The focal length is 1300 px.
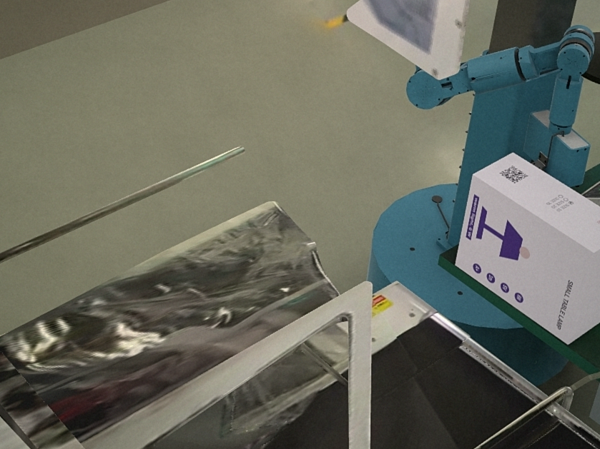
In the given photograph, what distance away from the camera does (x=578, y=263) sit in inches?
86.07

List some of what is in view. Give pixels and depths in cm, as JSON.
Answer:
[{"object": "white box", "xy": [538, 239], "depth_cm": 223.7}]

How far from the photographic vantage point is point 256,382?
6.877ft

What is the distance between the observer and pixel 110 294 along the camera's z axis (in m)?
2.125

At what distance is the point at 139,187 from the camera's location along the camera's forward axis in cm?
376.7

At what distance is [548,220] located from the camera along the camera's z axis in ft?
7.244

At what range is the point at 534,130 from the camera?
7.944 feet

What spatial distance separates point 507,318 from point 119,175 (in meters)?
1.322

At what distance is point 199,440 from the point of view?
1.993m

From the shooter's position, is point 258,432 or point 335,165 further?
point 335,165

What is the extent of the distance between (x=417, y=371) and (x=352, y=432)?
37.0 cm

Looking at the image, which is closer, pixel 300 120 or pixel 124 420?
pixel 124 420

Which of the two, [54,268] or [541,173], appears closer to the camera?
[541,173]

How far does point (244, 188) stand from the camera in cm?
380.0

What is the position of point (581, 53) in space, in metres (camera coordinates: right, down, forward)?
(0.496, -0.301, 2.281)

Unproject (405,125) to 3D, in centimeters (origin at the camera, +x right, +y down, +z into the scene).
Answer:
(33.4, -31.5, 411.5)

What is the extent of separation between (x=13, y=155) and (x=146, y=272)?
5.871 ft

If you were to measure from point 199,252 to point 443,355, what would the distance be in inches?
17.63
